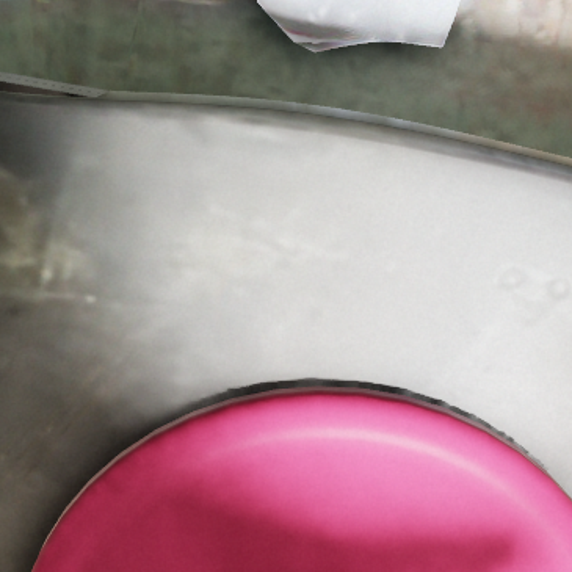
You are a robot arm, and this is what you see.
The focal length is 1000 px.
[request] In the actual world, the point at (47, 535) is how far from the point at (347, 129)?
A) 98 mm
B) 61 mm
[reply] A
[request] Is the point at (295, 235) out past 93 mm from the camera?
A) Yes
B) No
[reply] A
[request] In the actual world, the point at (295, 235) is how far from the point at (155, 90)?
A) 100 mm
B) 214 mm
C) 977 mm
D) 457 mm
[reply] A
